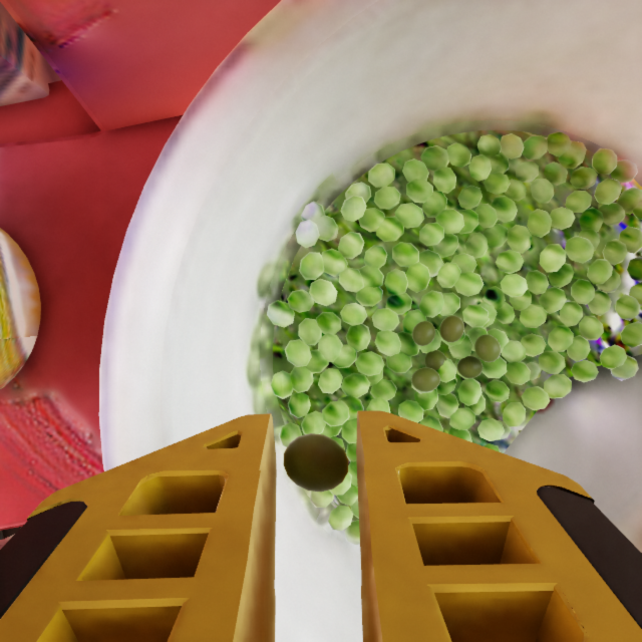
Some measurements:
Distance of the dark round pea at 321,467 relative to pixel 326,11? [m]
=> 0.112
What depth would a depth sensor at the camera report for pixel 326,11? [m]
=> 0.139
Measure how much further back pixel 71,173 is relative to the dark round pea at 321,467. [m]
=> 0.159
How far back is pixel 43,94 relative to pixel 381,56, as seen by the camera? [m]
=> 0.079
Tell me how much more distant pixel 359,354 is than pixel 447,555. [m]
=> 0.175
Length of the straight line joining pixel 24,102 and pixel 359,354? [m]
=> 0.188
